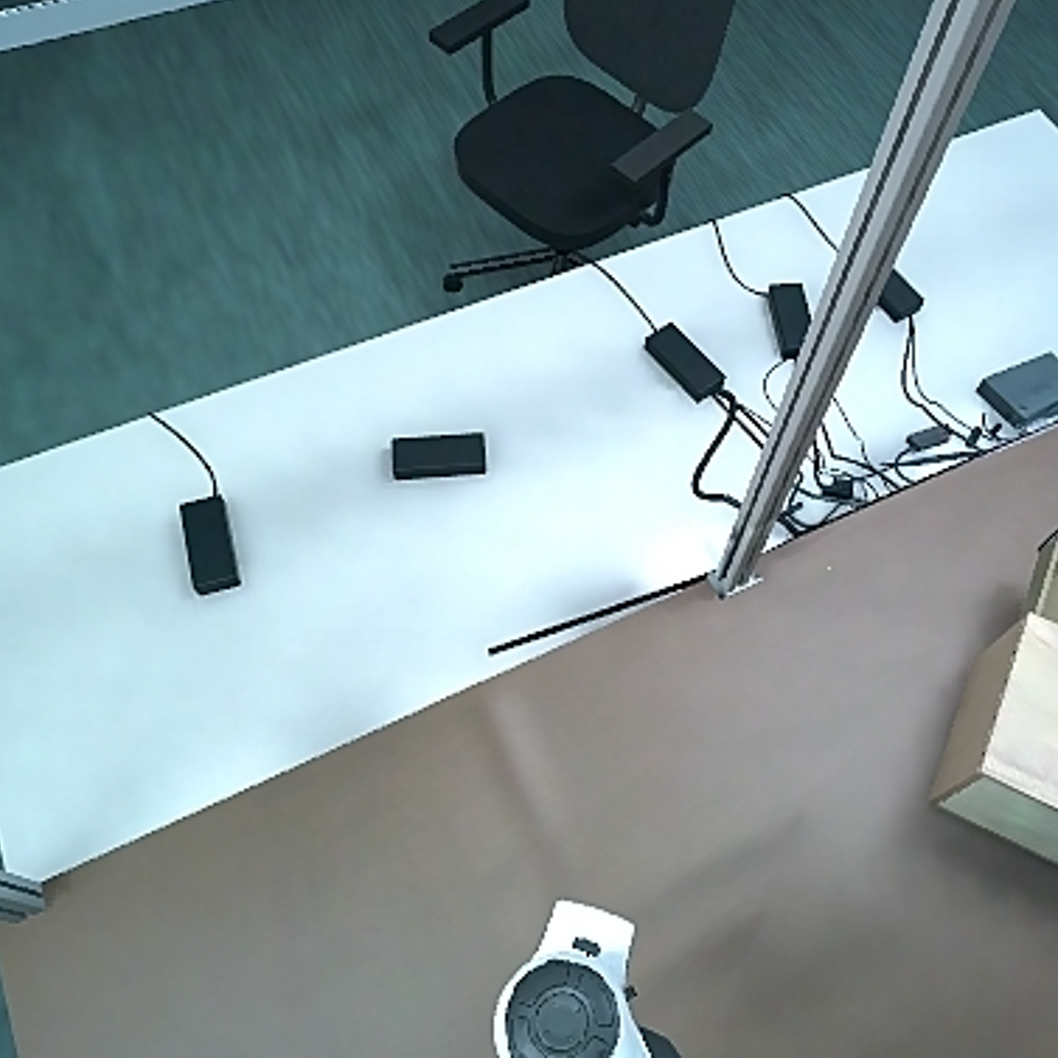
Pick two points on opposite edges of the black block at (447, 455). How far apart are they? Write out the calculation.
Physical size ≈ 15.6 cm
Edges: (393, 459), (485, 453)
Apparent size = sqrt((485 - 393)^2 + (459 - 453)^2) = 92 px
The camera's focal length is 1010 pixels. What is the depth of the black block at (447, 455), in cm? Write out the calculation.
Distance = focal length * physical size / apparent size = 1010 * 15.6 / 92 = 171.3 cm
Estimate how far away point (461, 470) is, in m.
1.736
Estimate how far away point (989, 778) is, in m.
1.336
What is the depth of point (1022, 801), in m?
1.353
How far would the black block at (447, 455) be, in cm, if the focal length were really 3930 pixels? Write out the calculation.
Distance = focal length * physical size / apparent size = 3930 * 15.6 / 92 = 666.4 cm
